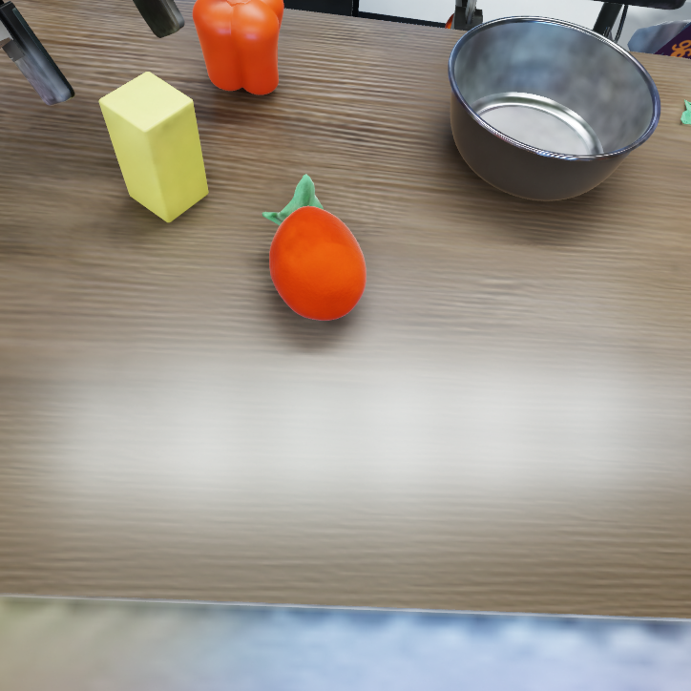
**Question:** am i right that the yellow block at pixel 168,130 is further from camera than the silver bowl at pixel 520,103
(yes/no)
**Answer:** No.

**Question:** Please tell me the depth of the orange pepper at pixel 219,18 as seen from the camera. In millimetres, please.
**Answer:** 335mm.

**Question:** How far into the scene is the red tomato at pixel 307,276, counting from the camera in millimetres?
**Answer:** 272mm.

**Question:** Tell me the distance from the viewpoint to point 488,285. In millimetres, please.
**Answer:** 323mm.

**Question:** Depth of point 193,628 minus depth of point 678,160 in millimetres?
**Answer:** -266mm.

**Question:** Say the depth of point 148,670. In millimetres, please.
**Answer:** 113mm.

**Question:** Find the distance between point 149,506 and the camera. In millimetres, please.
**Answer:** 256mm.

